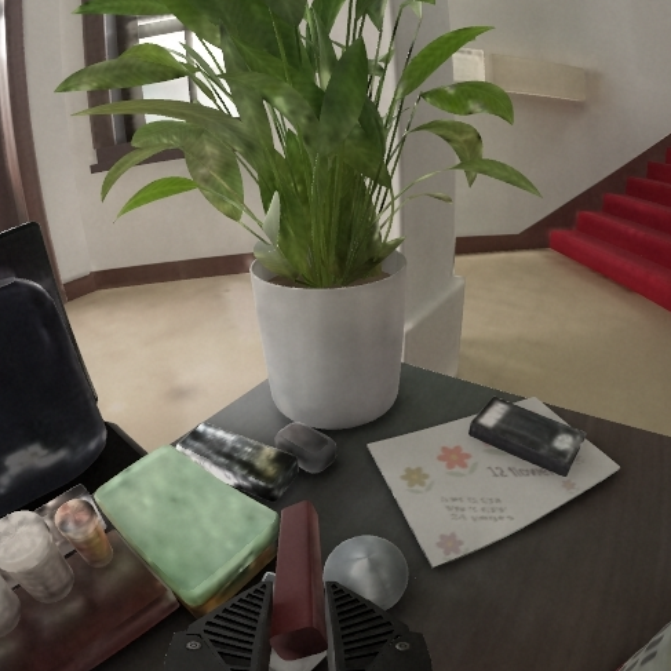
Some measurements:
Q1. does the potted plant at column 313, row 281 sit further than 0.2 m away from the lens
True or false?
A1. true

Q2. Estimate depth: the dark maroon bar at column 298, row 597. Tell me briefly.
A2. That's 0.153 m.

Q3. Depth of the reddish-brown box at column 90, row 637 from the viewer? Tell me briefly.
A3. Estimated at 0.200 m.

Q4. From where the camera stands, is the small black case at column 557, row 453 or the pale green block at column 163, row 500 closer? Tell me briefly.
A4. Should be the pale green block.

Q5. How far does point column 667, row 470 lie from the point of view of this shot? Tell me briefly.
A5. The camera is 0.334 m from point column 667, row 470.

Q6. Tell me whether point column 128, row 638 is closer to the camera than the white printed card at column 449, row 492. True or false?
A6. true

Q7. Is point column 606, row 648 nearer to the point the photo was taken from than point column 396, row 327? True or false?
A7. true

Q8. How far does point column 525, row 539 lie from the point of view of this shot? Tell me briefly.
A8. Close to 0.301 m.

